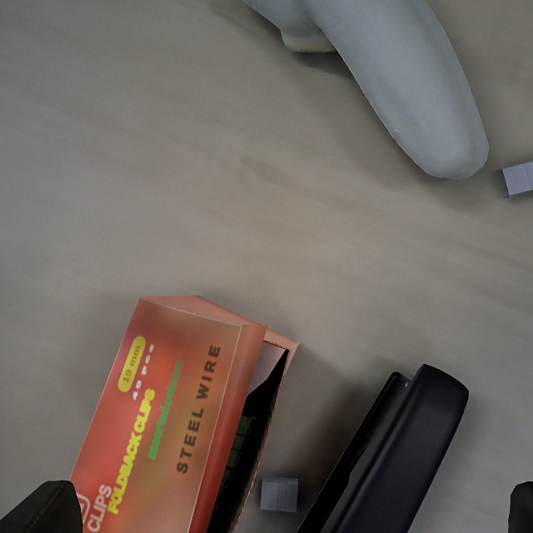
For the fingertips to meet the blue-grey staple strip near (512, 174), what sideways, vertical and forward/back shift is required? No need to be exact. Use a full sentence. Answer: In gripper coordinates, the offset from the fingertips to the blue-grey staple strip near (512, 174) is 4 inches to the right, 0 inches up and 7 inches forward.
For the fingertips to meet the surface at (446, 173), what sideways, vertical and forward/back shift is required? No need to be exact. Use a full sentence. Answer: In gripper coordinates, the offset from the fingertips to the surface at (446, 173) is 2 inches to the right, 1 inch up and 6 inches forward.
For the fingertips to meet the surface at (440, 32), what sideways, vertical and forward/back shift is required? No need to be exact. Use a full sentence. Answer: In gripper coordinates, the offset from the fingertips to the surface at (440, 32) is 2 inches to the right, 2 inches up and 7 inches forward.
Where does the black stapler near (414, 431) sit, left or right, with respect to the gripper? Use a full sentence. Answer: The black stapler near (414, 431) lies to the gripper's right.
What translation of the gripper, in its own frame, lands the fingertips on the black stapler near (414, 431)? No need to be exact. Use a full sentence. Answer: Using the gripper's own axes, the move from the fingertips to the black stapler near (414, 431) is 2 inches to the right, 3 inches down and 3 inches forward.
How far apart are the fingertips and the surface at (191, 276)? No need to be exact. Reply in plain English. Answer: Straight-line range from the fingertips to the surface at (191, 276): 6 inches.
